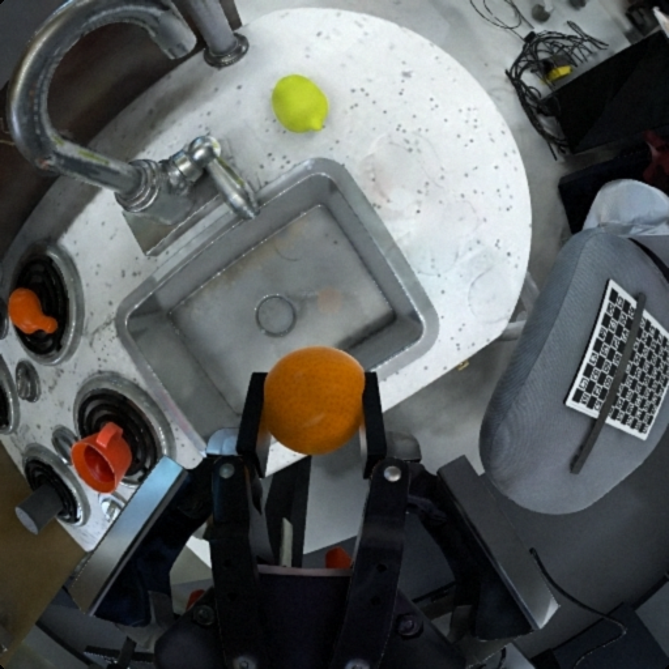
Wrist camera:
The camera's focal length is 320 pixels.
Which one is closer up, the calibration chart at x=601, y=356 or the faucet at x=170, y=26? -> the faucet
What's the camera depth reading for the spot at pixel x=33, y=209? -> roughly 232 mm
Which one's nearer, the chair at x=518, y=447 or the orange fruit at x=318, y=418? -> the orange fruit
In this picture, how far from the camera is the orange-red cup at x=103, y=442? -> roughly 224 mm
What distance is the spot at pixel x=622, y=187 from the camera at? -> roughly 295 mm
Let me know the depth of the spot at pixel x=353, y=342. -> roughly 331 mm
